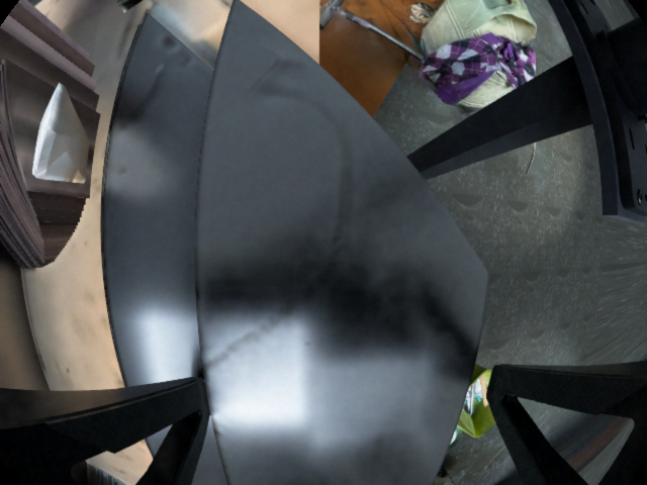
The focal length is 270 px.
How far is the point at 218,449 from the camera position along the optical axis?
0.235 feet

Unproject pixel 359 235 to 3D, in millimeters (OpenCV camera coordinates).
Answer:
(10, -2, 72)

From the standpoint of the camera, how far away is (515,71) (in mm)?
377

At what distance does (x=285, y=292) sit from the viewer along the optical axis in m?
0.071

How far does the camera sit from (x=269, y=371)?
72 mm

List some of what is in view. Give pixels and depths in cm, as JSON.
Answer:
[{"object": "purple checked cloth", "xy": [448, 80], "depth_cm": 45.0}, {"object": "grey metal sheet", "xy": [374, 393], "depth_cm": 7.6}]

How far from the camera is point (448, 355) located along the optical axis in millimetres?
78

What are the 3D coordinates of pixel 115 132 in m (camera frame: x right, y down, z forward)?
(-0.068, -0.036, 0.065)

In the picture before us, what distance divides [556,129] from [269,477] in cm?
31.5

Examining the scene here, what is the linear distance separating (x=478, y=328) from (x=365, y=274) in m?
0.047

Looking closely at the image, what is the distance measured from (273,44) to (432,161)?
0.356 metres

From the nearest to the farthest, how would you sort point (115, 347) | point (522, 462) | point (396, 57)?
1. point (522, 462)
2. point (115, 347)
3. point (396, 57)

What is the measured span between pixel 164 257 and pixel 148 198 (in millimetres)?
18

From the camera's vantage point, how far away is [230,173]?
0.223ft

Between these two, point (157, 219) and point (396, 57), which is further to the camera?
point (396, 57)

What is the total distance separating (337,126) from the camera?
70mm

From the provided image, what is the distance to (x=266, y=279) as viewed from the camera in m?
0.071

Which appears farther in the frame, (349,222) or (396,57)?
(396,57)
